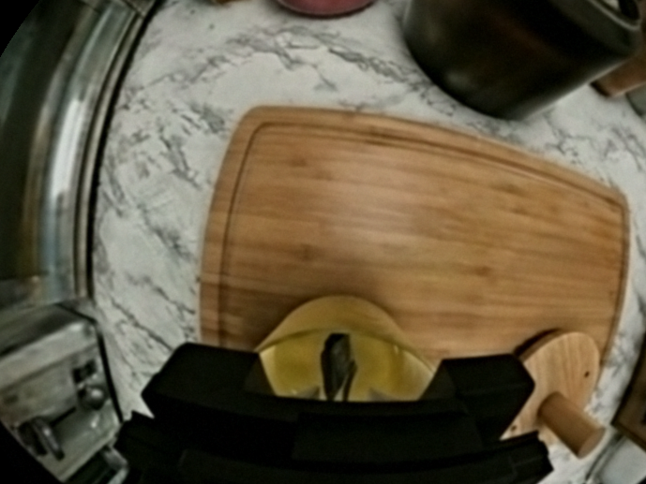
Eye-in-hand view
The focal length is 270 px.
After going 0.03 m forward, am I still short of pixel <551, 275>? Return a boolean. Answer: True
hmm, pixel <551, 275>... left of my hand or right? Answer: right
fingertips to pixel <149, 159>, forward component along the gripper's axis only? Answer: Something like 0.102 m.
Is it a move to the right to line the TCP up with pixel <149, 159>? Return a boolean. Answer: False
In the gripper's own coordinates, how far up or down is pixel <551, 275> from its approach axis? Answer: In the gripper's own frame, the vertical correction needed to align with pixel <551, 275> is 0.046 m up.
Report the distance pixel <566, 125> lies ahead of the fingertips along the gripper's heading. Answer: It's 0.125 m.
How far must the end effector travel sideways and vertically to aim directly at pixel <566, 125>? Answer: The offset is 0.229 m right and 0.184 m up.
